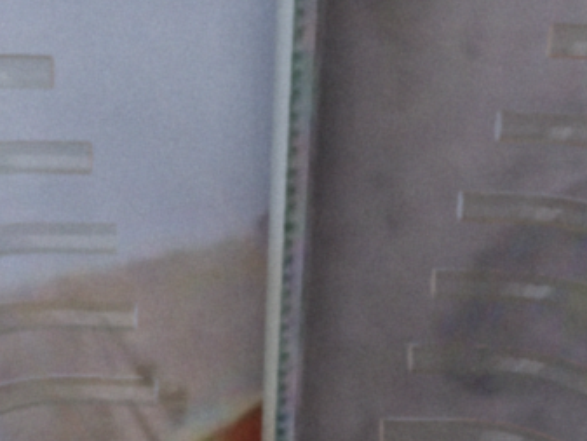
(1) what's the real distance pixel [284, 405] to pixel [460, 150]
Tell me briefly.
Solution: ~0.039 meters
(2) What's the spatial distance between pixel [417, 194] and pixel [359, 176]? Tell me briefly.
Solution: Around 0.007 meters, point to point.
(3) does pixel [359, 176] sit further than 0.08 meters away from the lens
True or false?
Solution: true
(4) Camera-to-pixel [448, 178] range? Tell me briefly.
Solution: Roughly 0.125 meters from the viewpoint.
